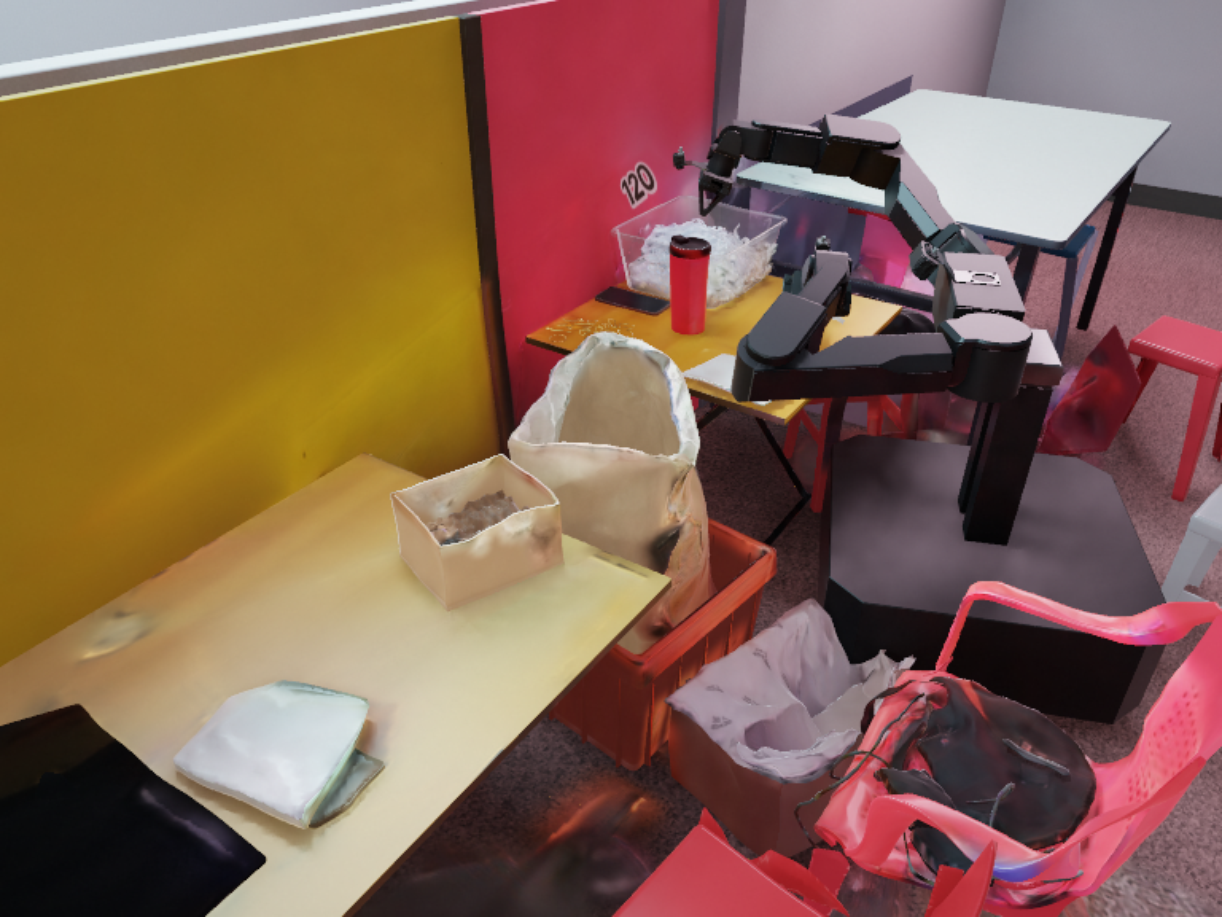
(1) Is the cardboard box at (482, 577)'s width under 0.5 metres? Answer in JSON.
Solution: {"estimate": true}
